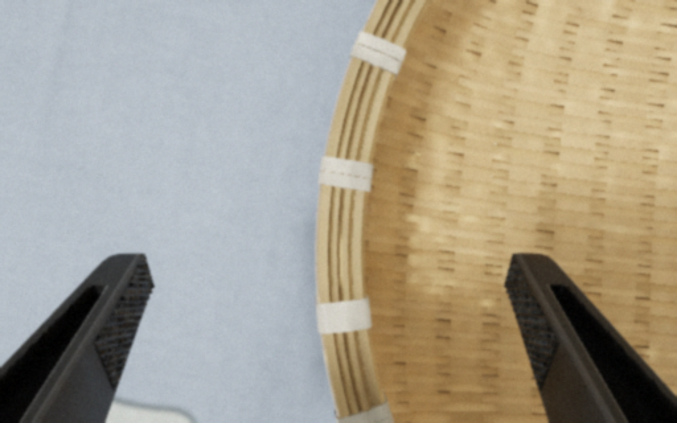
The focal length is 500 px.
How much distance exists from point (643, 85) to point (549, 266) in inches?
5.55

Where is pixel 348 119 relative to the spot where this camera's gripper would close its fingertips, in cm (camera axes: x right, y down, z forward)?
(0.4, -3.5, 1.4)

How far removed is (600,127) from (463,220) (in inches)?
2.70

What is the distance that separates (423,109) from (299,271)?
80 millimetres

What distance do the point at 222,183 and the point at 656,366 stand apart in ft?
0.602

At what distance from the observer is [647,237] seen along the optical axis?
0.198m

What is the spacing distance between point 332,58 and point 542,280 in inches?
5.57

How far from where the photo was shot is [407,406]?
162 millimetres

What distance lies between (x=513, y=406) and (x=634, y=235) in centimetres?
8.2

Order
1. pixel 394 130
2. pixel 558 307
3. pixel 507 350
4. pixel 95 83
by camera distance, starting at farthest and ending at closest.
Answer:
pixel 95 83
pixel 507 350
pixel 394 130
pixel 558 307

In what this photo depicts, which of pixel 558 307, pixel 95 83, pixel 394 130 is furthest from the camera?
pixel 95 83

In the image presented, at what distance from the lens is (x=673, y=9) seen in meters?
0.197

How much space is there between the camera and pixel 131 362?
0.657 ft

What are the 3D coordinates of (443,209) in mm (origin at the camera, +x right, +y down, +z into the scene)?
(38, -1, 185)

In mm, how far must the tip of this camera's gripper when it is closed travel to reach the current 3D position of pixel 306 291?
96

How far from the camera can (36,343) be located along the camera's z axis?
0.271 feet

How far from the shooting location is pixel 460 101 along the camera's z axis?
0.185m

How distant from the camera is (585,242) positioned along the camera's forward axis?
0.644ft

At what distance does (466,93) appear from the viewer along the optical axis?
7.27 inches

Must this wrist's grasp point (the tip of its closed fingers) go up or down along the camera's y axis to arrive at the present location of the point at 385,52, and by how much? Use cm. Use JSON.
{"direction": "up", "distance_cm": 5.2}

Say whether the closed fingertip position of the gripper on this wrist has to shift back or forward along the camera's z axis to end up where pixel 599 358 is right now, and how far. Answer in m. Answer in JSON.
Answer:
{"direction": "back", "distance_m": 0.026}

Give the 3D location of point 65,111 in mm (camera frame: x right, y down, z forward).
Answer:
(-112, -41, 207)

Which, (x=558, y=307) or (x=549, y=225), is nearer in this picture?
(x=558, y=307)

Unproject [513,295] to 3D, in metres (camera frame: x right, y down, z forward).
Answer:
(0.037, 0.018, 0.107)

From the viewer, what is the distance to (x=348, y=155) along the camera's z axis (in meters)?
0.122

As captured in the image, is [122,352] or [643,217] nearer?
[122,352]

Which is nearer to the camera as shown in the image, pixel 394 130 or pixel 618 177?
pixel 394 130
